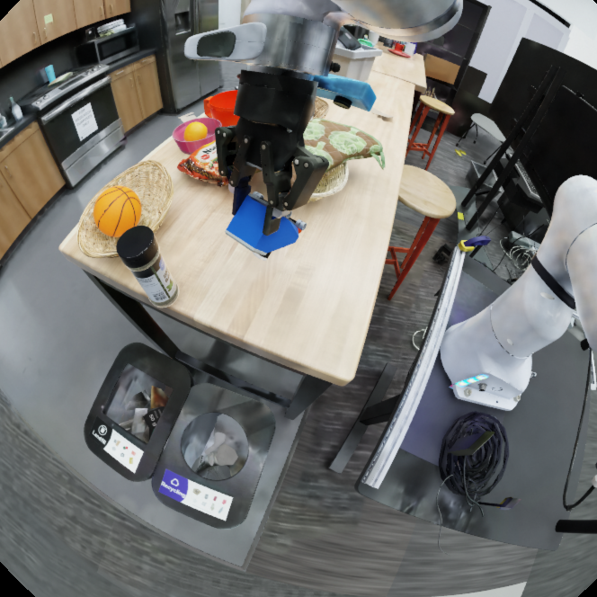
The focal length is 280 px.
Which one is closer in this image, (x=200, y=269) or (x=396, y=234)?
(x=200, y=269)

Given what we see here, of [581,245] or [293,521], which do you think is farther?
[293,521]

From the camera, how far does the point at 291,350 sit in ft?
1.217

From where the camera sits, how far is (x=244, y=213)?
315 mm

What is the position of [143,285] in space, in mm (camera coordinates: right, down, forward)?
(-201, -16, 326)

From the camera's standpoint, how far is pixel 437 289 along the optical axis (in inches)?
66.63

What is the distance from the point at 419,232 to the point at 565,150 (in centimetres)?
95.6

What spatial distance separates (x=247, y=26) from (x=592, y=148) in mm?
1433

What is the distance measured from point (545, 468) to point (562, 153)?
1.378 meters

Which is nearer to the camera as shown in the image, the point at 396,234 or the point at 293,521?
the point at 293,521

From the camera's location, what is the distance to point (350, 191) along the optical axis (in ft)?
1.770

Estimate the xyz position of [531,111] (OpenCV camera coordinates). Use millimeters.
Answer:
(1384, -1105, 991)

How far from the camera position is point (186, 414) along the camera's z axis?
0.712m

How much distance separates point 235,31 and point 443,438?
61.2cm

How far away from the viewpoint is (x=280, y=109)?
0.200m

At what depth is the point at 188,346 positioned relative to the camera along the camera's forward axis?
4.459ft

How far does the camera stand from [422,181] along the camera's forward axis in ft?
3.662

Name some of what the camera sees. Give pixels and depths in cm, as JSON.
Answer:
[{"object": "grey recycling bin", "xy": [213, 465], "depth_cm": 91.3}, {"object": "orange ball", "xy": [118, 207], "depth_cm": 36.6}, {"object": "stool", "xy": [420, 196], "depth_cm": 104.9}, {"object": "spice jar", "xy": [165, 288], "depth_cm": 35.1}, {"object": "dark grey waste bin", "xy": [122, 429], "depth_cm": 66.0}]
